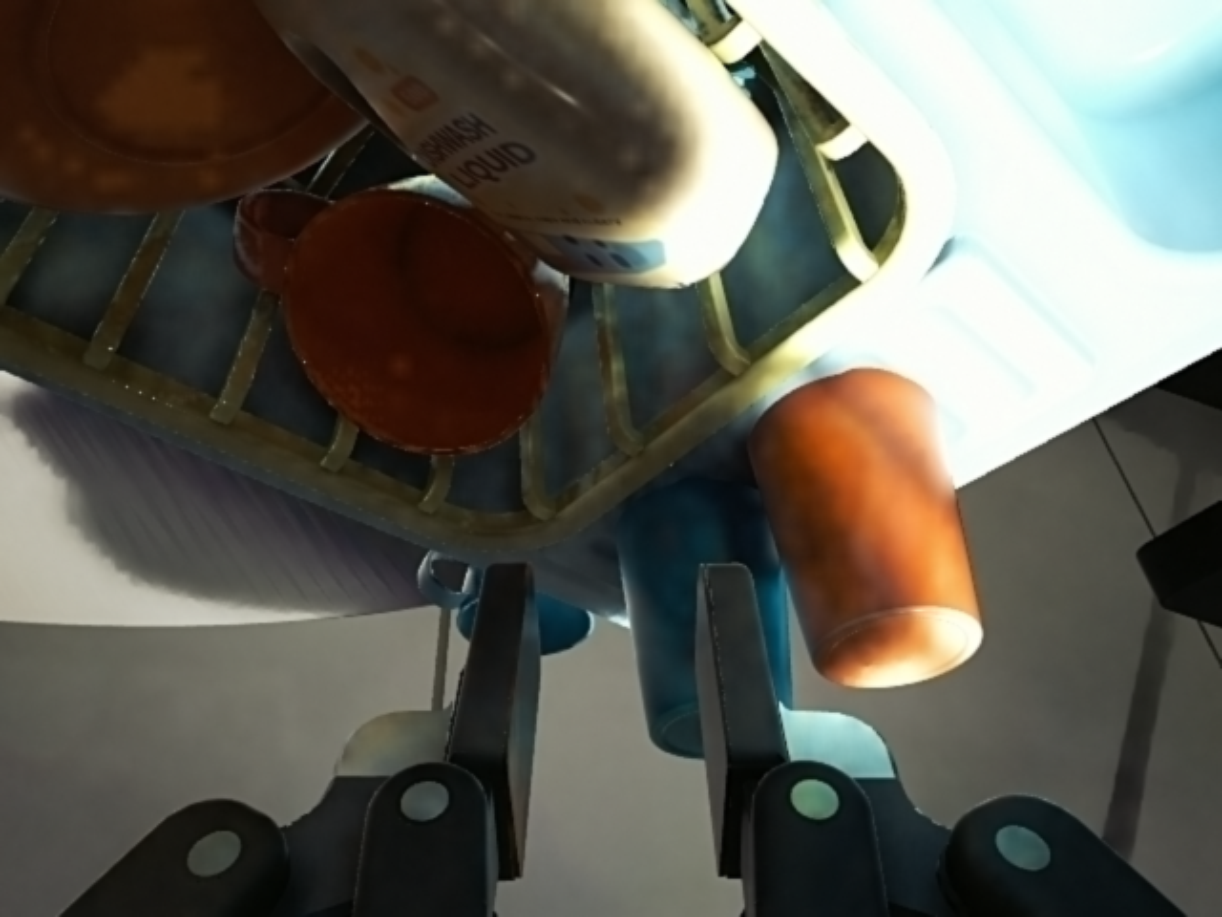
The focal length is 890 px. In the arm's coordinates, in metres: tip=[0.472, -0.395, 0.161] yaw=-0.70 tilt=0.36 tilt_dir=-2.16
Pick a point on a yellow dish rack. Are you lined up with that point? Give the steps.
Yellow dish rack: at (873, 102)
Where the gripper would land: (591, 158)
Error right in the image ≈ 0.041 m
Error up in the image ≈ 0.049 m
Image right, in the arm's axes = (cos(yaw), sin(yaw)) = (cos(-0.70), sin(-0.70)) = (0.765, -0.644)
Image up, in the arm's axes = (-sin(yaw), cos(yaw)) = (0.644, 0.765)
Move = error right · image right + error up · image up = 0.041 · (0.765, -0.644) + 0.049 · (0.644, 0.765) = (0.063, 0.011) m
Goal = tip + move = (0.472, -0.395) + (0.063, 0.011) = (0.535, -0.384) m
Distance to move = √(0.063² + 0.011²) = 0.064 m
Lined up (within 0.02 m)? 0.064 ≥ 0.02, so no
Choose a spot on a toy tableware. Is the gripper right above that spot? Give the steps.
Toy tableware: at (434, 373)
Where the gripper would land: (591, 158)
Error right in the image ≈ -0.040 m
Error up in the image ≈ -0.036 m
Image right, in the arm's axes = (cos(yaw), sin(yaw)) = (cos(-0.70), sin(-0.70)) = (0.765, -0.644)
Image up, in the arm's axes = (-sin(yaw), cos(yaw)) = (0.644, 0.765)
Move = error right · image right + error up · image up = -0.040 · (0.765, -0.644) + (-0.036) · (0.644, 0.765) = (-0.054, -0.002) m
Goal = tip + move = (0.472, -0.395) + (-0.054, -0.002) = (0.418, -0.397) m
Distance to move = √((-0.054)² + (-0.002)²) = 0.054 m
Lined up (within 0.02 m)? 0.054 ≥ 0.02, so no
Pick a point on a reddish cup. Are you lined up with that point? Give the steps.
Reddish cup: at (825, 490)
Where the gripper would land: (591, 158)
Error right in the image ≈ 0.041 m
Error up in the image ≈ -0.016 m
Image right, in the arm's axes = (cos(yaw), sin(yaw)) = (cos(-0.70), sin(-0.70)) = (0.765, -0.644)
Image up, in the arm's axes = (-sin(yaw), cos(yaw)) = (0.644, 0.765)
Move = error right · image right + error up · image up = 0.041 · (0.765, -0.644) + (-0.016) · (0.644, 0.765) = (0.021, -0.039) m
Goal = tip + move = (0.472, -0.395) + (0.021, -0.039) = (0.493, -0.434) m
Distance to move = √(0.021² + (-0.039)²) = 0.044 m
Lined up (within 0.02 m)? 0.044 ≥ 0.02, so no
